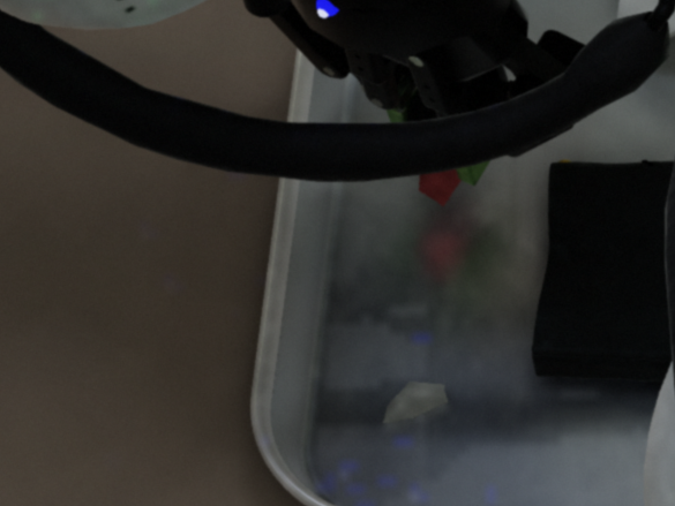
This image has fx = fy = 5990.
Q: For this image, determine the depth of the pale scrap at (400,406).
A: 203 cm
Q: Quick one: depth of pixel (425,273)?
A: 206 cm
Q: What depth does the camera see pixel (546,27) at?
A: 211 cm
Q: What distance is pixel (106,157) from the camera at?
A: 209 cm
